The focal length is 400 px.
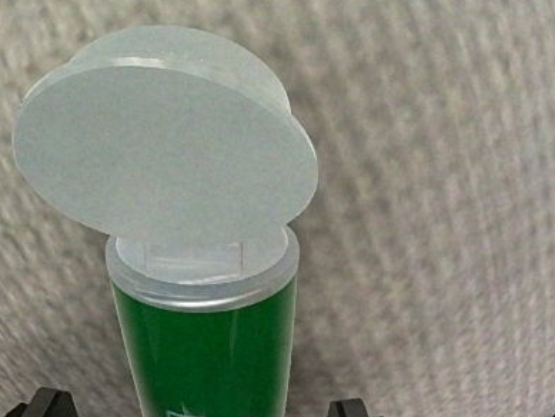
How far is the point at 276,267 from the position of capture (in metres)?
0.067

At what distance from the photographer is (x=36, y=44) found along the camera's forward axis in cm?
7.8

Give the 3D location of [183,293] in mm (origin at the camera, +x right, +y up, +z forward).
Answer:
(-14, -13, 59)

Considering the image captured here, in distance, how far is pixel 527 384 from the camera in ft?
0.457

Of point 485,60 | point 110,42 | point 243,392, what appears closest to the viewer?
point 110,42

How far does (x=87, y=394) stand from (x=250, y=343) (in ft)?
0.287

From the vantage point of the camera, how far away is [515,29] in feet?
0.292

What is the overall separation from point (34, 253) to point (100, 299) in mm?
23

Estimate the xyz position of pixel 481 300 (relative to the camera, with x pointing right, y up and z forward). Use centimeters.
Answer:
(6.7, -3.2, 11.7)

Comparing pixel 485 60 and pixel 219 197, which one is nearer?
pixel 219 197

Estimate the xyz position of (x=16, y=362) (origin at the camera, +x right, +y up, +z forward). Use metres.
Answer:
(-0.087, -0.057, 0.109)

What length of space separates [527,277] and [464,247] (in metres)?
0.034

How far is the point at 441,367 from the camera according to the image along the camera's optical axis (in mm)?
126

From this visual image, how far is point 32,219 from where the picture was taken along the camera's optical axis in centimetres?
9.3

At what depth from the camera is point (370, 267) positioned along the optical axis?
108 millimetres

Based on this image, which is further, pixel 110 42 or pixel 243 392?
pixel 243 392

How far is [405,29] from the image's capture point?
0.087 metres

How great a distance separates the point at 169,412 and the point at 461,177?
9.2 cm

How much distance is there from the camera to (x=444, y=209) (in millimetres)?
104

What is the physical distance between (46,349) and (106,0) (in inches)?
4.19

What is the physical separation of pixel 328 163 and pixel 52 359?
106 mm

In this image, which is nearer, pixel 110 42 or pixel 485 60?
pixel 110 42

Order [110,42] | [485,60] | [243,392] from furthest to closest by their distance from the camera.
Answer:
[485,60] > [243,392] > [110,42]
